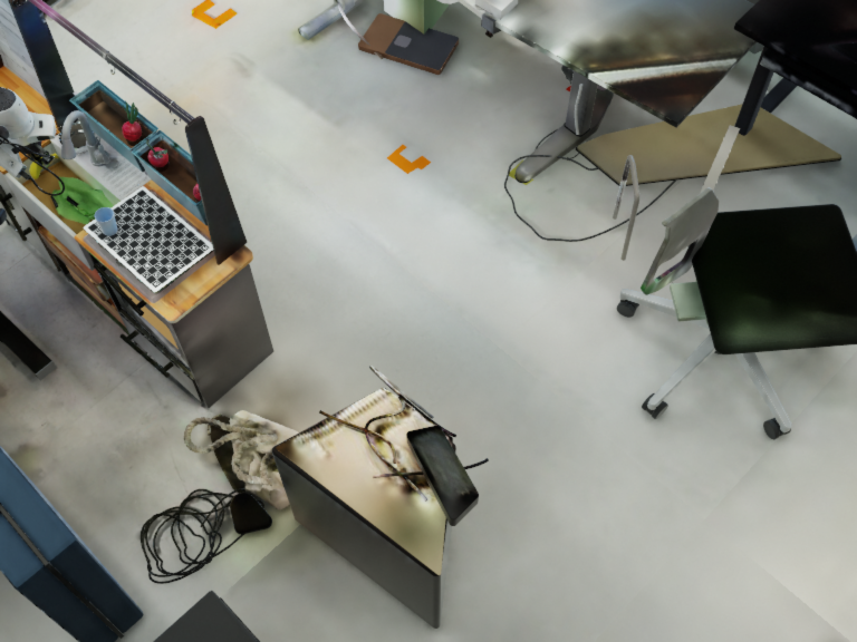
How about the black rounded block at pixel [246, 518], does it exceed 0.23 meters across? Write 1 for yes and 0 for no.
Answer:
0
Any idea how far the black rounded block at pixel [246, 518] is from the work chair at pixel [735, 266]? Round it.
Answer:
1.5 meters.
